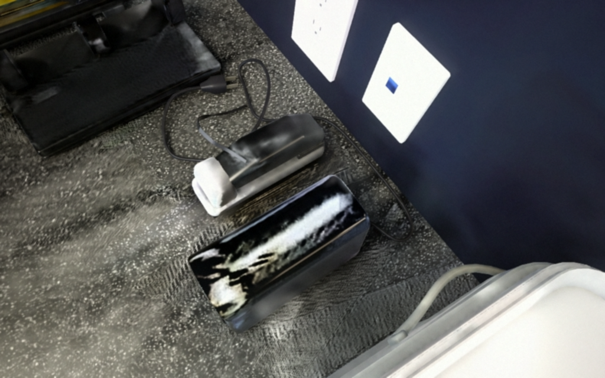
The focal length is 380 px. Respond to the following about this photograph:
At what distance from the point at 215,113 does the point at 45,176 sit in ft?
0.70

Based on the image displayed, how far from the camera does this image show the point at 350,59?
0.43 meters

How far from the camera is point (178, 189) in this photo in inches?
18.20

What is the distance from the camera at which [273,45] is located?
0.57 m

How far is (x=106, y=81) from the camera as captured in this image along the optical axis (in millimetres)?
488

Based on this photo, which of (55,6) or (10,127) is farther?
(55,6)

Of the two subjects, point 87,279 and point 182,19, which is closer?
point 87,279

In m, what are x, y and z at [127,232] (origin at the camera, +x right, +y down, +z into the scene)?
(-0.198, 0.049, 0.436)

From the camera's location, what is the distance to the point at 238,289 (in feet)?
1.07

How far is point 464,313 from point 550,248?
0.18 m

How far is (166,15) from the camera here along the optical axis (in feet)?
1.69

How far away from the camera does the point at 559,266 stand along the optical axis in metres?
0.21

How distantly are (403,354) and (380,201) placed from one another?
297 mm

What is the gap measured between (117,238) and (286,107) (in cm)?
26.8

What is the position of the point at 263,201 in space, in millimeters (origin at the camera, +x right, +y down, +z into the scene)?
(-48, 15, 468)

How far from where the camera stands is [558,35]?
0.797 feet

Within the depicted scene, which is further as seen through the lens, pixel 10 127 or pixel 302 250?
pixel 10 127
